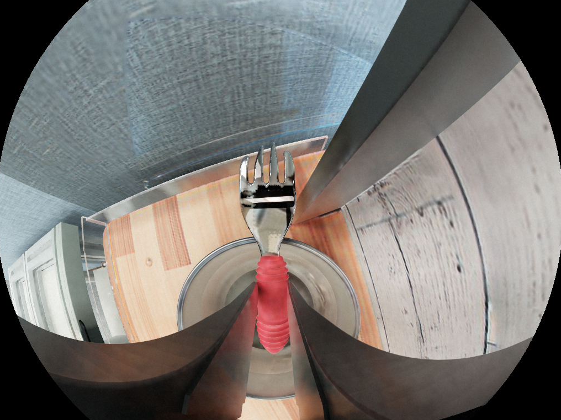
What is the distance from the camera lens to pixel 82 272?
0.18m

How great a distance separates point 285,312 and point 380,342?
4.59 inches

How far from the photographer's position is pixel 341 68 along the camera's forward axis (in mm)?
154

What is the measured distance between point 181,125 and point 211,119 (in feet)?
0.10

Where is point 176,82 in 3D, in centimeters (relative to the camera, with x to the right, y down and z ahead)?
(-8.3, -10.2, 11.8)

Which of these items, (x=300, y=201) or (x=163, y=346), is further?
(x=300, y=201)

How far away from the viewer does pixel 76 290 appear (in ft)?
0.50

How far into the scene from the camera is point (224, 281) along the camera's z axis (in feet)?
0.49

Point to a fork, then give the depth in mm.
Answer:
(262,206), 91 mm

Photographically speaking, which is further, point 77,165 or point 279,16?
point 77,165

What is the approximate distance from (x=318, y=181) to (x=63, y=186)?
11.83 inches

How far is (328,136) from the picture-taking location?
291mm

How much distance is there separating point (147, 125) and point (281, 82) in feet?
0.44

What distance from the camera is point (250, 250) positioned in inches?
5.39

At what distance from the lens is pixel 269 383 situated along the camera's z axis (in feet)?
0.35

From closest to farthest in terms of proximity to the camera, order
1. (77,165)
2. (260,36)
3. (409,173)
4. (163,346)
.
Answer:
(163,346) < (409,173) < (260,36) < (77,165)

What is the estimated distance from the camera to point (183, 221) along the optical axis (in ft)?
0.54

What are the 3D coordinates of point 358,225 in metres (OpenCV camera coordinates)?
(0.062, 0.012, 0.147)
